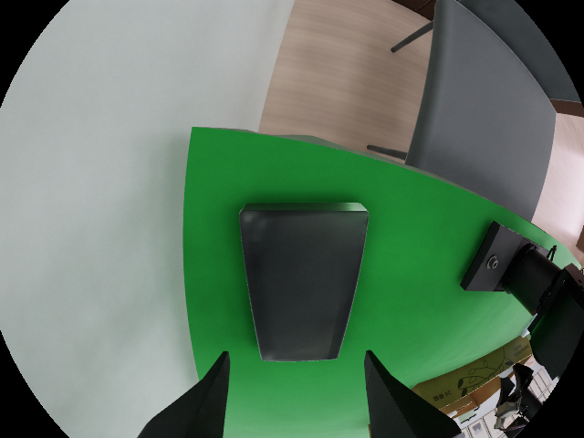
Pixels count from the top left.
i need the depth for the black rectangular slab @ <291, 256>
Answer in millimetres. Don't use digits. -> one hundred thirty-four millimetres
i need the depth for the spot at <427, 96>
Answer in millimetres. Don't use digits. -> three hundred twenty-eight millimetres
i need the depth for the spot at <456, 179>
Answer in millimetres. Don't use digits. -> three hundred seventy-two millimetres
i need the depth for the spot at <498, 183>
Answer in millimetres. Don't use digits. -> three hundred seventy-three millimetres
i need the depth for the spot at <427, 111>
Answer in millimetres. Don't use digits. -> three hundred thirty-three millimetres
